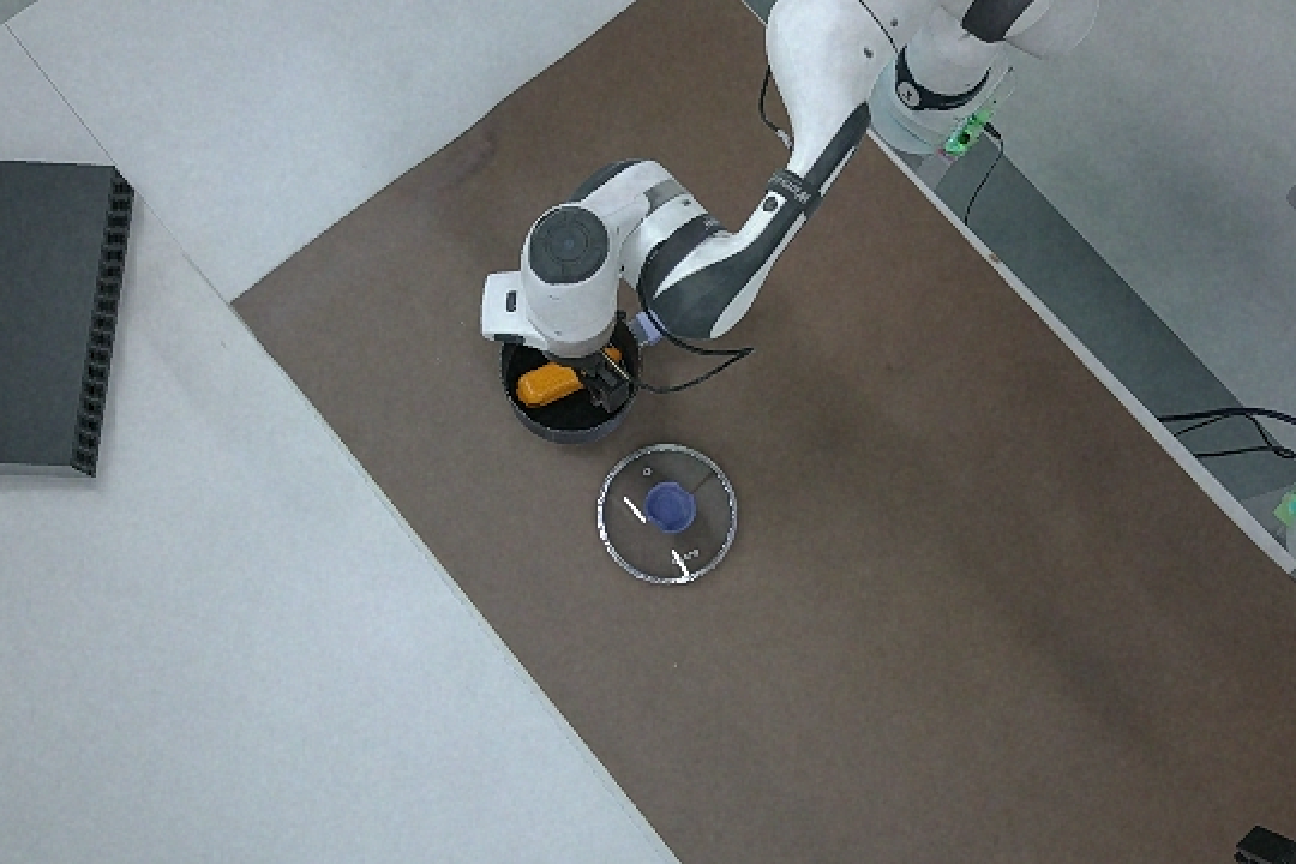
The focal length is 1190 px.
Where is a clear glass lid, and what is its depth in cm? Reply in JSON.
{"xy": [656, 529], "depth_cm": 144.0}
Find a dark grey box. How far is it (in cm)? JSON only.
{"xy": [8, 397], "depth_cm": 140.1}
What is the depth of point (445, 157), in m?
1.569
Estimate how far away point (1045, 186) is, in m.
2.384
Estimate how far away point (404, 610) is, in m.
1.433
